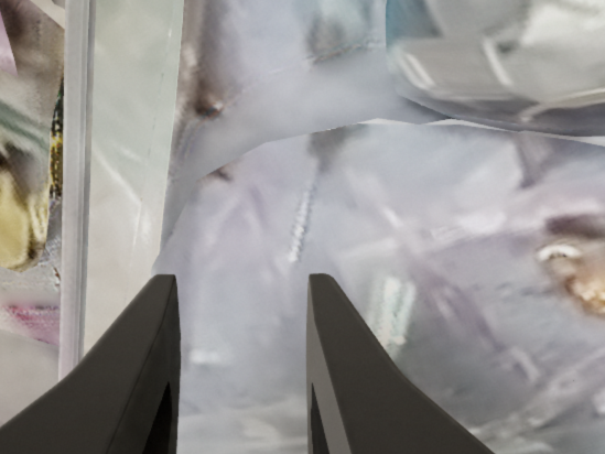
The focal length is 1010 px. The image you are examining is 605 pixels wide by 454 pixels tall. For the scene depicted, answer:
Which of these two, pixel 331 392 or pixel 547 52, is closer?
pixel 331 392

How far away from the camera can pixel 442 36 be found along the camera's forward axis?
0.173 meters

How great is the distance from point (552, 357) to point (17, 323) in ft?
0.455

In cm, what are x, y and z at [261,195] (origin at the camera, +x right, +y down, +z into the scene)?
(-0.9, -0.7, 21.5)

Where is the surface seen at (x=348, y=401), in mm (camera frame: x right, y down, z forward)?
(4, 17, 96)

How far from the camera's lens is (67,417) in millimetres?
92

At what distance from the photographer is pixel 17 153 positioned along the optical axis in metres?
0.227

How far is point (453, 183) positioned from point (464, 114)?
0.014 m

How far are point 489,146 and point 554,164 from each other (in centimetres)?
1.2

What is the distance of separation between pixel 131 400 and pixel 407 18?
99 millimetres

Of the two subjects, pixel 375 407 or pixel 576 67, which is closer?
pixel 375 407

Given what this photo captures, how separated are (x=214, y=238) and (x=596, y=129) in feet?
0.277

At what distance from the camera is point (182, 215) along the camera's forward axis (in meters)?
0.224

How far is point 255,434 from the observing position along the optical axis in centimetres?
25.4

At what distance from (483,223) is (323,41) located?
49 mm

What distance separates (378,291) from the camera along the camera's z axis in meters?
0.217

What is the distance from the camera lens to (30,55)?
20.9cm

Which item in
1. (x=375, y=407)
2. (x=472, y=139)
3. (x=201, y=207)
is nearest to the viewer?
(x=375, y=407)

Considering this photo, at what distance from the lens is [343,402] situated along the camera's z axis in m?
0.096

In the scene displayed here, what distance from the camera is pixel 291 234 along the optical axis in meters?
0.217

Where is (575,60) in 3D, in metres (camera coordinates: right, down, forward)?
(0.044, -0.027, 0.167)

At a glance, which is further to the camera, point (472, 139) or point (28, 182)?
point (28, 182)

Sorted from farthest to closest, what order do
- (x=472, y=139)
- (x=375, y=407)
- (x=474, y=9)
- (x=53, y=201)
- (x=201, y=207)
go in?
(x=53, y=201), (x=201, y=207), (x=472, y=139), (x=474, y=9), (x=375, y=407)
